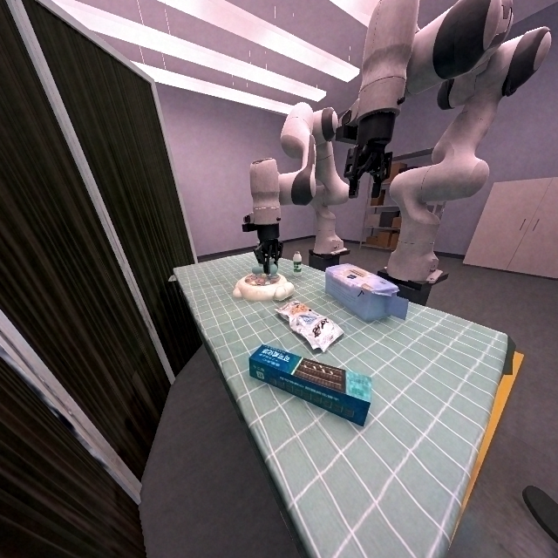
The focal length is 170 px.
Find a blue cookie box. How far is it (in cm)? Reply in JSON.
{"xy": [294, 372], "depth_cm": 28.6}
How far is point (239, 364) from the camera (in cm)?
35.9
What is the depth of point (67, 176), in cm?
59.2
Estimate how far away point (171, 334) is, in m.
1.108
